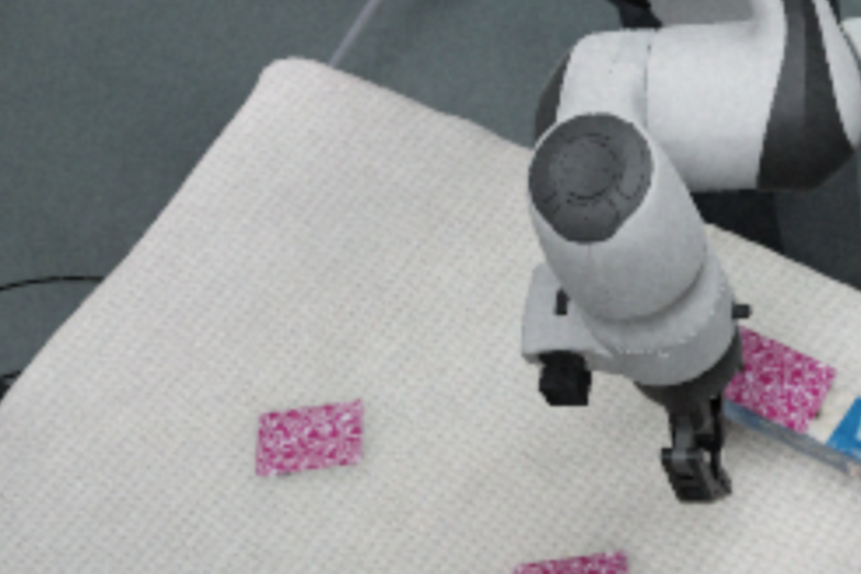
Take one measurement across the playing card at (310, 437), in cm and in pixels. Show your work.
Physical span ≈ 8.8 cm
Edge pixels: (255, 445), (363, 430)
Apparent span = sqrt((363 - 255)^2 + (445 - 430)^2) = 109 px
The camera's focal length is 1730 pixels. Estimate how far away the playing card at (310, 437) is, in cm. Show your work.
Depth = focal length * physical span / apparent span = 1730 * 8.8 / 109 = 139.7 cm
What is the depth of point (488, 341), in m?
1.389
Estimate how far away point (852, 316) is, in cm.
134.6
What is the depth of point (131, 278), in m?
1.476
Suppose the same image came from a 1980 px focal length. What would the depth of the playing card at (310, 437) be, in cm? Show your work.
Depth = focal length * physical span / apparent span = 1980 * 8.8 / 109 = 159.9 cm
